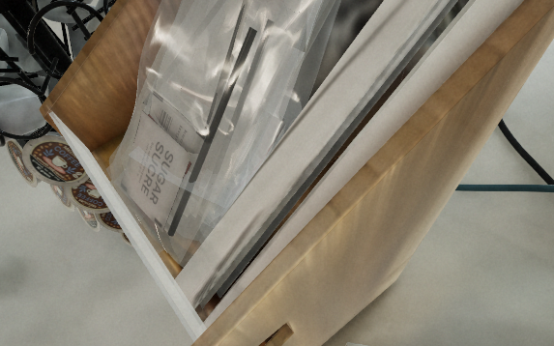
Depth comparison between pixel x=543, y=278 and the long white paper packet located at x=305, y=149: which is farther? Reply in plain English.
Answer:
I'd go with pixel x=543, y=278.
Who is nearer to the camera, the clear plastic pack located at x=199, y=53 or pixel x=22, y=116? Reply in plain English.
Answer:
The clear plastic pack located at x=199, y=53 is closer to the camera.
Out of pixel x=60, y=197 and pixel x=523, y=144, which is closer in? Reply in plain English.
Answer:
Pixel x=60, y=197 is closer.
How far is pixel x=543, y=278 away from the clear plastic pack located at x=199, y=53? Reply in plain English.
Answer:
approx 0.475 m
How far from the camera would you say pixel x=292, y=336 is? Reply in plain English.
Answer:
About 0.269 m.
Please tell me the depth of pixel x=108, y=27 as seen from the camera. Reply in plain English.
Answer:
Close to 0.218 m.
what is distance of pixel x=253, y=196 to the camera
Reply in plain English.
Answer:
The camera is 0.190 m from pixel x=253, y=196.
